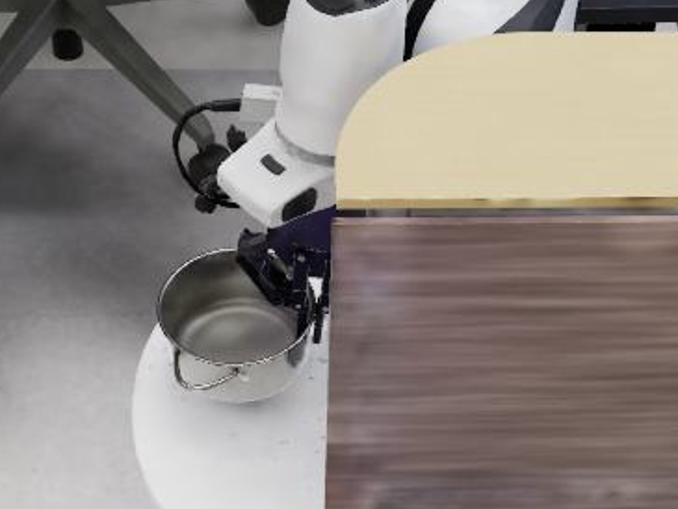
* **the surface at x=428, y=247 depth (from camera):** 1000 mm
* **the surface at x=363, y=374 camera distance:** 1083 mm
* **the surface at x=86, y=158–the surface at x=363, y=374 distance:** 1413 mm
* **front-most of the surface at x=86, y=158, the surface at x=482, y=469:** The surface at x=482, y=469
* **camera range to the surface at x=177, y=155:** 1330 mm
